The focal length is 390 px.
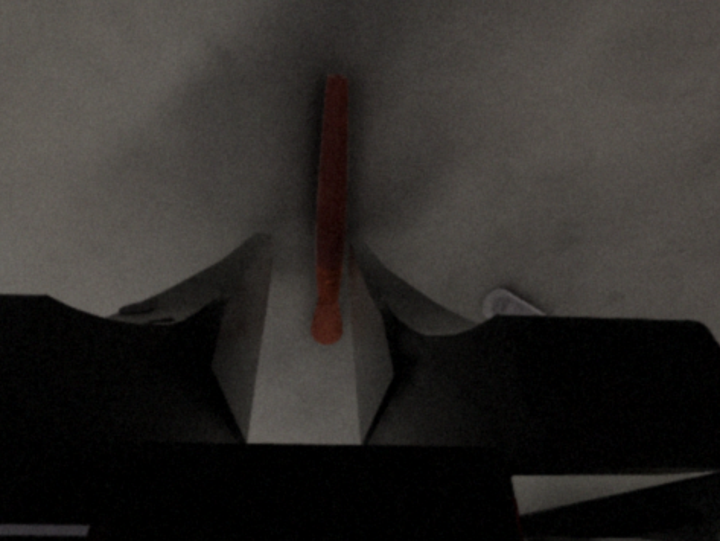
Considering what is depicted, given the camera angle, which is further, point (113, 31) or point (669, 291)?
point (669, 291)

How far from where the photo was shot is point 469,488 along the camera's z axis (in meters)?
0.028

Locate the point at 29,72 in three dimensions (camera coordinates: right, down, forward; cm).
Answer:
(-10.4, -6.2, 11.9)

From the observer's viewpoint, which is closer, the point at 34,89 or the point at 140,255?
the point at 34,89

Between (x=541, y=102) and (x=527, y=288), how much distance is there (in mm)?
84

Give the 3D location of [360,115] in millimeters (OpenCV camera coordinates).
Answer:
(-1, -52, 133)

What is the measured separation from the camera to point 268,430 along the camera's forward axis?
25.7 centimetres

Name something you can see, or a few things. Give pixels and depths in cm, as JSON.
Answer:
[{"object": "orange makeup brush", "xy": [331, 139], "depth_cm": 12.6}]

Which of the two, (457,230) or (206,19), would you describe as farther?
(457,230)

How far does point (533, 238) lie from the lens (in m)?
0.168

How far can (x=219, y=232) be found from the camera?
15.9cm

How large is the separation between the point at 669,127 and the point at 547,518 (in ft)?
1.185

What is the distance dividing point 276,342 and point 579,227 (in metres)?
0.148

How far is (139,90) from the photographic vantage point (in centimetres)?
12.4

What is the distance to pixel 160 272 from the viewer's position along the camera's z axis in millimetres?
170

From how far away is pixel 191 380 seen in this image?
7.0cm

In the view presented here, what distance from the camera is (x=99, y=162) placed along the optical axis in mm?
138

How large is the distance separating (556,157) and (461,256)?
0.051m
